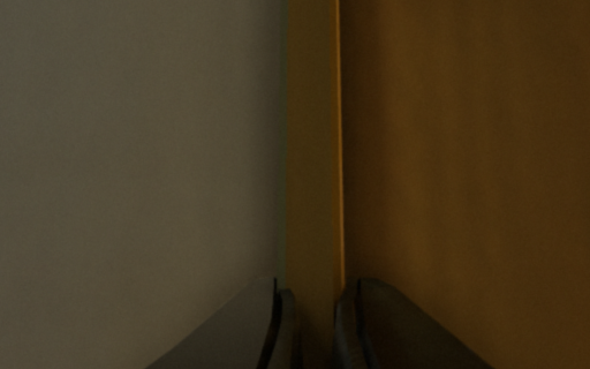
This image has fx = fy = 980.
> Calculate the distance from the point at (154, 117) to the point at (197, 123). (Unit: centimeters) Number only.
0.5
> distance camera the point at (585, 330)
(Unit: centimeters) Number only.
9.3
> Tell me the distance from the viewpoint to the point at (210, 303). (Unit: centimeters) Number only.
10.4
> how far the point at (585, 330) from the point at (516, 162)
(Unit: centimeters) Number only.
1.9
